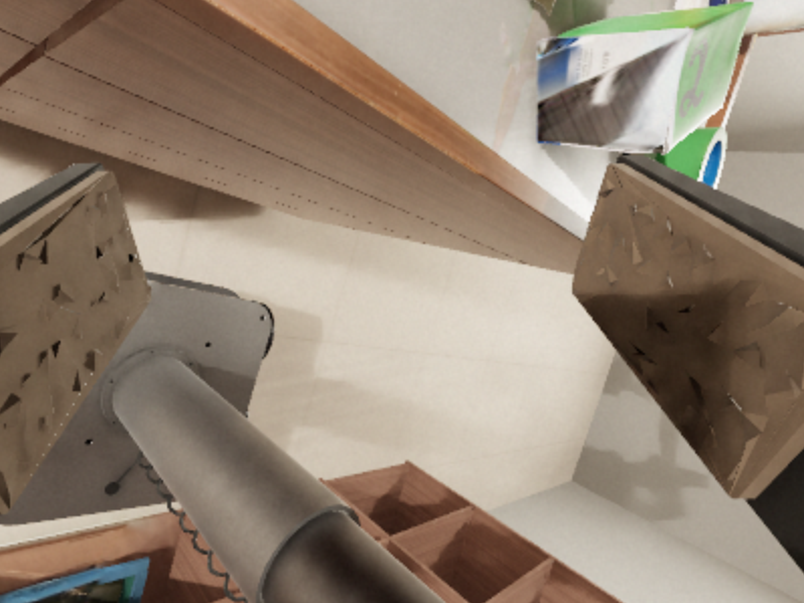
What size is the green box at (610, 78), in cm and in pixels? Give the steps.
True span ≈ 15.5 cm
Opposite edges: (536, 78), (731, 78)
Apparent span = 731 − 536 = 195 px
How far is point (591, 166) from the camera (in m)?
0.45
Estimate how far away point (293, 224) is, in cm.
142.0
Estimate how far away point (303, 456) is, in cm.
171.7
